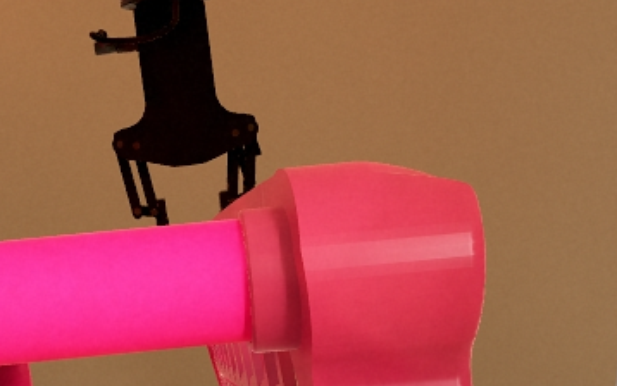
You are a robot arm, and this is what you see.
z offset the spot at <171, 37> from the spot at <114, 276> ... 43.7 cm
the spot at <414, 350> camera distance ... 21.4 cm
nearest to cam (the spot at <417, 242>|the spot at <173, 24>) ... the spot at <417, 242>
